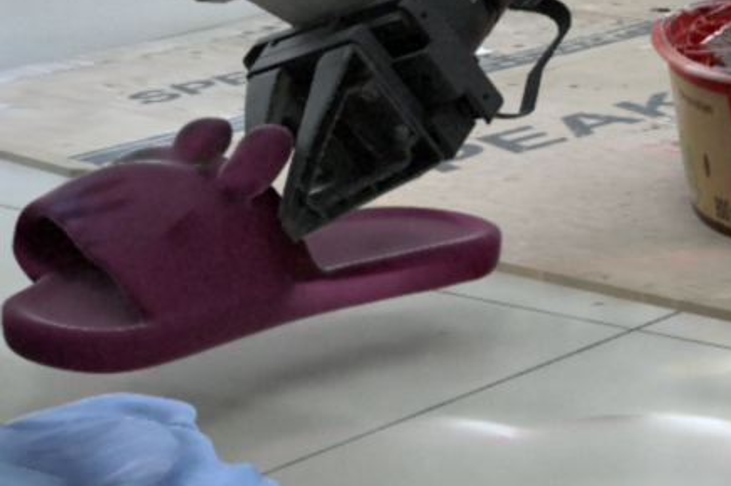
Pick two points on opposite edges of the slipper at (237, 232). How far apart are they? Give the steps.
Actual size ≈ 9.3 cm
Endpoints: (207, 117), (264, 330)
Apparent size = √((264 − 207)² + (330 − 117)²) = 220 px
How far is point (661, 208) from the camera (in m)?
1.609
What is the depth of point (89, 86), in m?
1.906
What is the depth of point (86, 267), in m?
1.373
